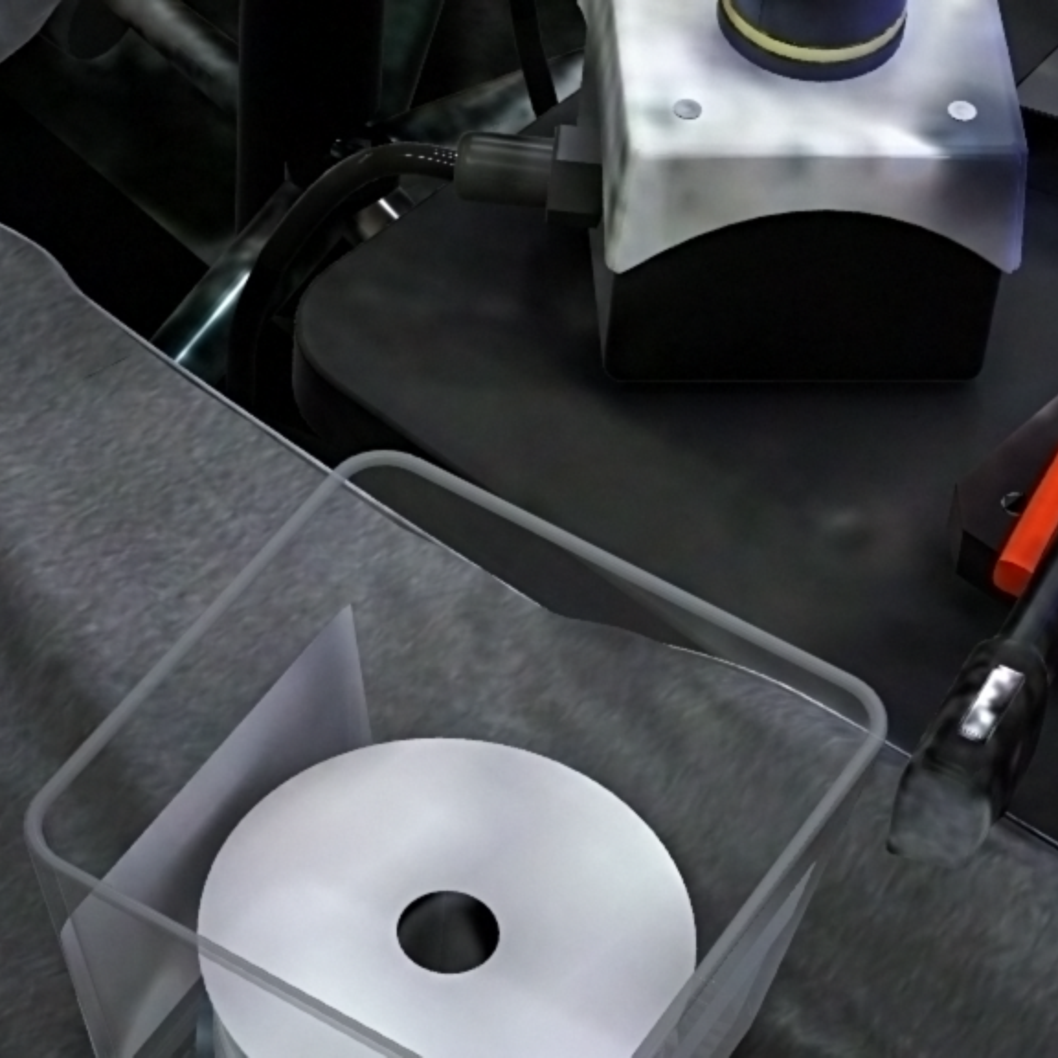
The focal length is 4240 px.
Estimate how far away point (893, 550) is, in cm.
80.4
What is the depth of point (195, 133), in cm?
191.7
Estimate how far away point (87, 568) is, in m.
0.774
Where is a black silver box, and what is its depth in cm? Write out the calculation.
Position in the image: (711, 259)
Endpoints: (453, 191), (1024, 191)
Size in pixels = 1024 − 453 = 571 px
Real size ≈ 11.3 cm
Depth = focal length × real size ÷ size in pixels = 4240 × 11.3 ÷ 571 = 83.9 cm
